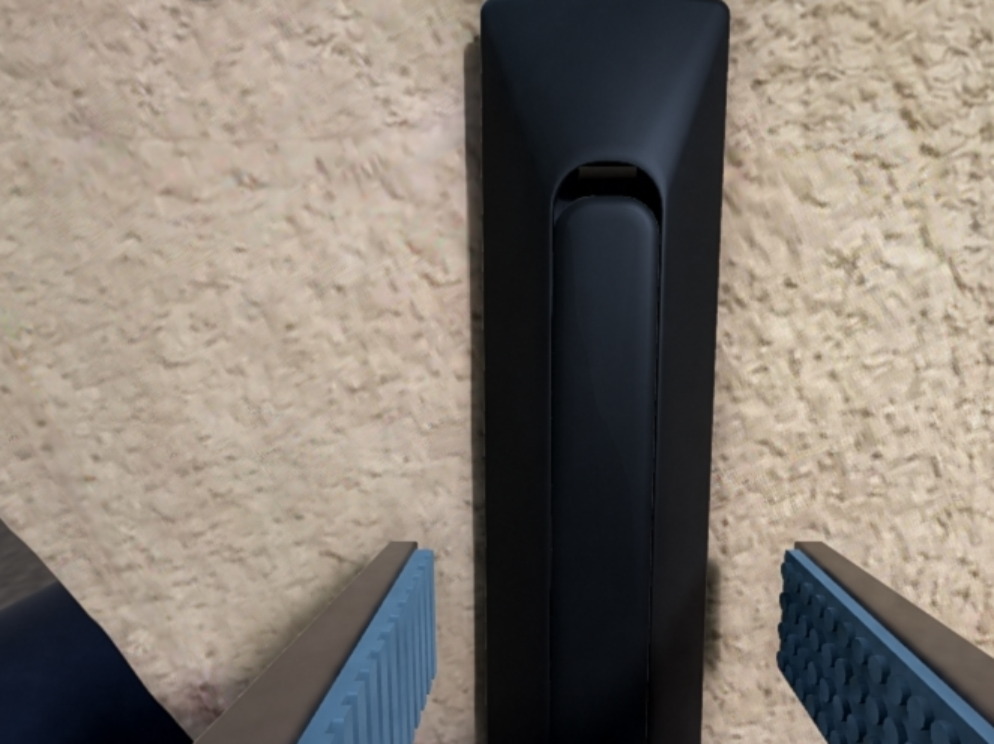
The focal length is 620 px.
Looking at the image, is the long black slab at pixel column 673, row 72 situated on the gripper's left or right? right
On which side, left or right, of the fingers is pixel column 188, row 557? left
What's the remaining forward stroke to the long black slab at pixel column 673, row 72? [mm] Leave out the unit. 8
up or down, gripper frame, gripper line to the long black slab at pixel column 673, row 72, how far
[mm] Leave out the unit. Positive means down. -90
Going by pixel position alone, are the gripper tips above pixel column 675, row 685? yes
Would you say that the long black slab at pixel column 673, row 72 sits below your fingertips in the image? no
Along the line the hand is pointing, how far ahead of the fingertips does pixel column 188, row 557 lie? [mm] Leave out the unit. 20
